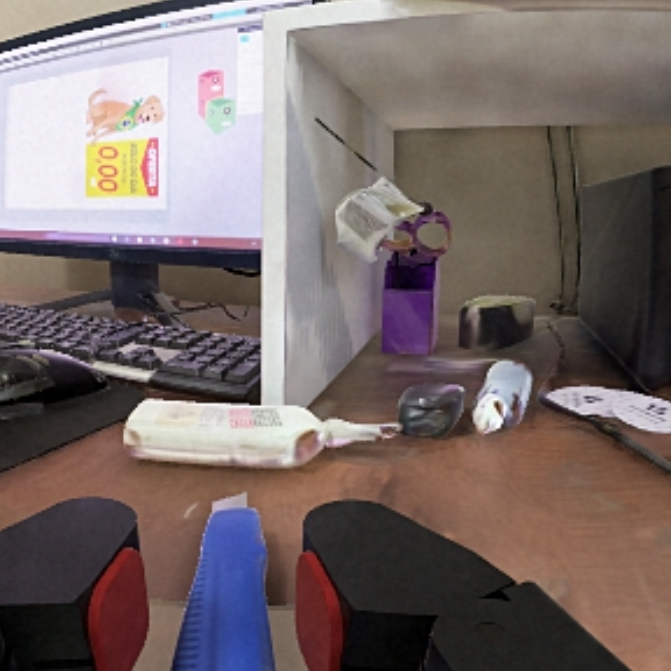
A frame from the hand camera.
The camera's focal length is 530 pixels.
### Tell me the distance between the camera and the black keyboard seen at column 140, row 355. A rough figure will do.
I'd estimate 42 cm.

### depth of the black printer seen at column 660, row 308
A rough figure will do.
Roughly 35 cm.

### Depth estimate for point column 429, row 352, please. A rough figure will do.
Estimated at 51 cm.

### When you look at this picture and think about how far things are from the camera, which would you say is nearer, point column 145, row 194 or point column 278, row 173?
Point column 278, row 173 is the nearer one.

